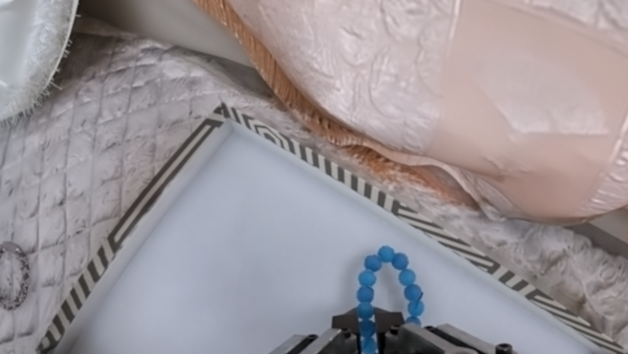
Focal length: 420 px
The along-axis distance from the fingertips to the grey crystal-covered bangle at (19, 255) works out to 2.2 inches.
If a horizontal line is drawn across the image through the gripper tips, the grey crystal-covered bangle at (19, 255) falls above it.
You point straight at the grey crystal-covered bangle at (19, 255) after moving 11.7 inches to the left and 0.6 inches up.
